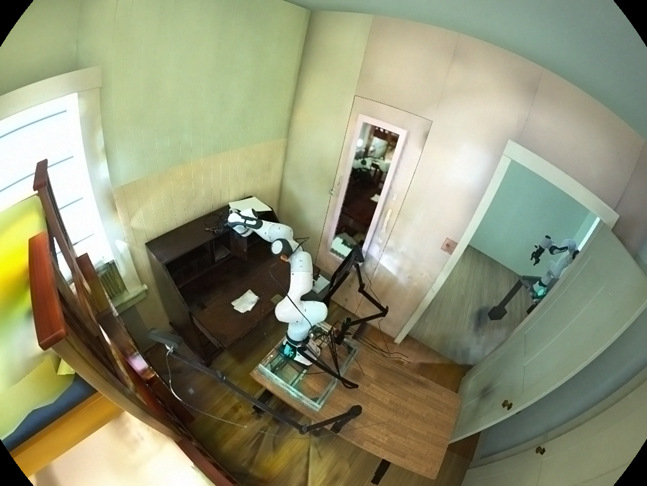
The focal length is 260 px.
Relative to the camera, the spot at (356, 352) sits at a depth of five feet.
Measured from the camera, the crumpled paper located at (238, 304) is five feet away.
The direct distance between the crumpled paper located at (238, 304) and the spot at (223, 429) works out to three feet.
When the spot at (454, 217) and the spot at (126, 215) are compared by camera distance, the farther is the spot at (454, 217).
